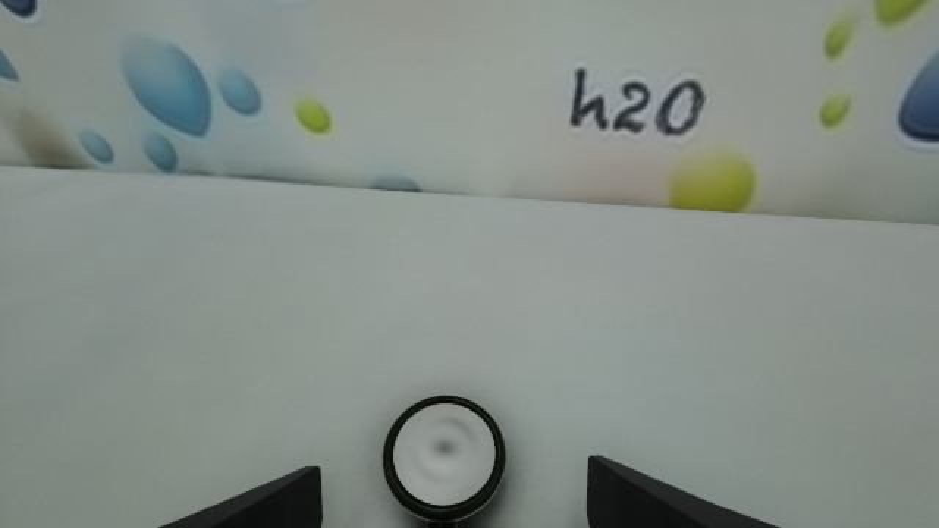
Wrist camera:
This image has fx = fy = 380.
Input: With a tolerance of 48 millimeters, is the gripper pointed at the spot at (103, 499)?
Output: No.
Input: What advance is still needed to bring the fingertips level with the spot at (82, 297)?
Output: 100 millimeters.
Input: Find the gripper-frame vertical offset from the pointing axis to the spot at (82, 297).
Output: Up 24 millimeters.
Input: Looking down from my wrist, is the spot at (71, 471) off to my left?
Output: Yes.
Input: how far ahead along the gripper direction is the spot at (103, 499)
Output: 26 millimeters.
Input: how much to nudge the hand left or right for the spot at (82, 297)
Output: Left 181 millimeters.
